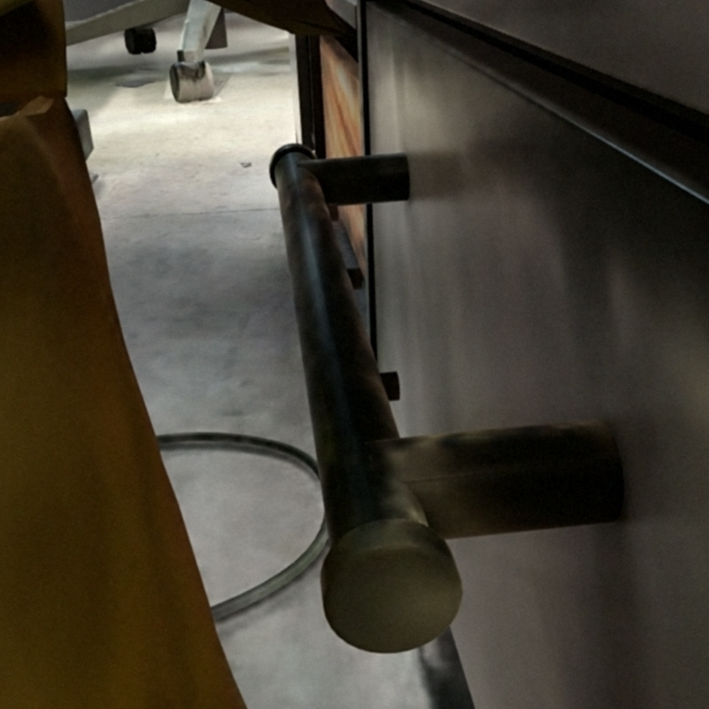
The surface at (679, 620) closer than the surface at (321, 266)? Yes or no?
Yes.
The surface at (609, 351) closer than the surface at (268, 90)? Yes or no?
Yes.
The surface at (413, 203) closer than the surface at (419, 603)? Yes or no?
No.
I want to know how far the surface at (635, 151) is from the surface at (609, 351). Give it in inches. No need to be exact. Leave out the unit.
1
How far off is the surface at (635, 151) from whoever took this picture, in inches? No need to be exact. Leave out the unit.
4
How far off is the surface at (321, 266) from the surface at (268, 90), in inches? No need to be exact. Leave out the unit.
53
Distance, the surface at (679, 620) to the surface at (413, 203), in inches? No need to be exact. Leave out the unit.
7
